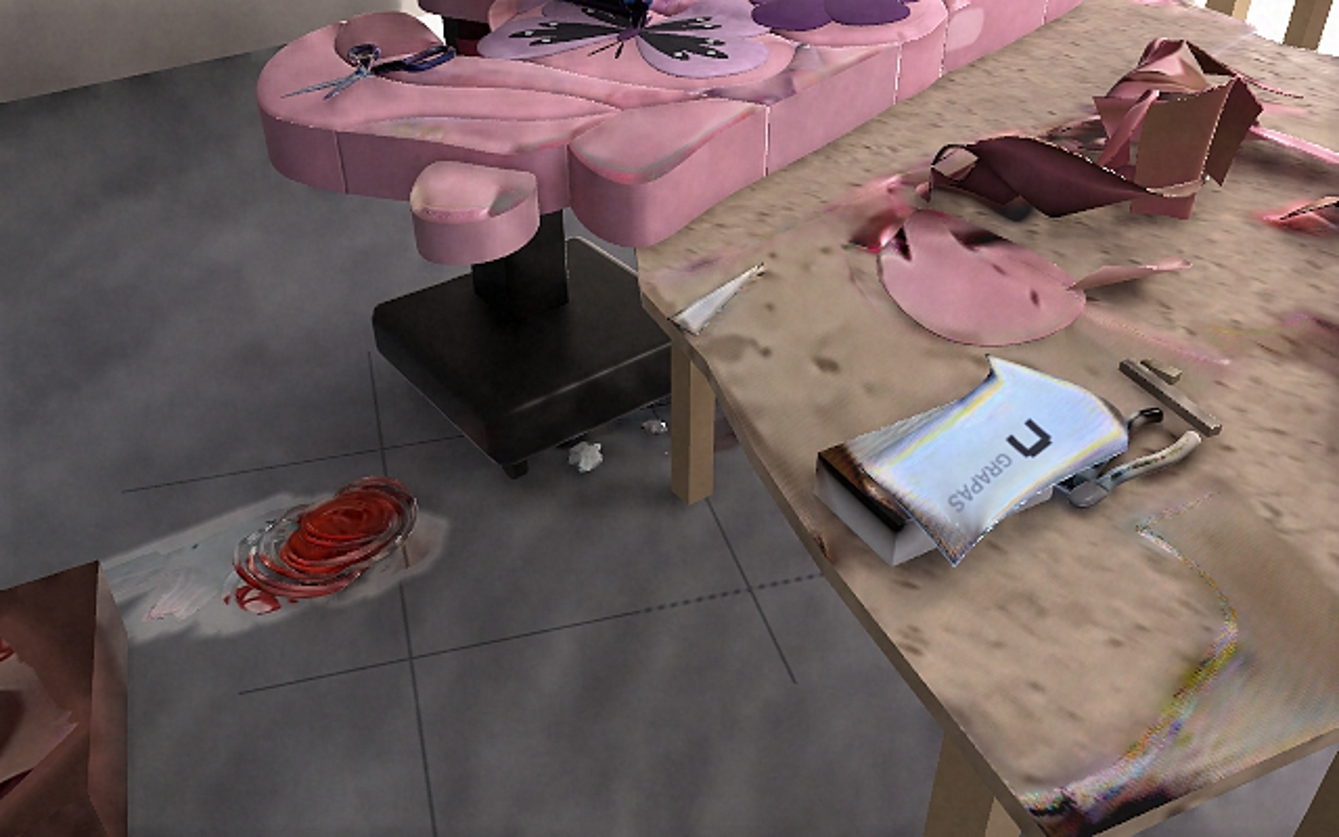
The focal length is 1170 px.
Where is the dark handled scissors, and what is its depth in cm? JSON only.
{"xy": [360, 74], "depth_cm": 134.4}
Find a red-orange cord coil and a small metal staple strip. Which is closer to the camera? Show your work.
Red-orange cord coil: at (350, 515), depth ≈ 219.9 cm
Small metal staple strip: at (1206, 421), depth ≈ 93.6 cm
Depths: 93.6 < 219.9
Closer to the camera: small metal staple strip
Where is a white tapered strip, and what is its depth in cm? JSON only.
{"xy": [701, 314], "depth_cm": 108.4}
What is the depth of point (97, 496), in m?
2.38
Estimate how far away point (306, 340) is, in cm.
286.6
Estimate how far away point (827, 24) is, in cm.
148.9
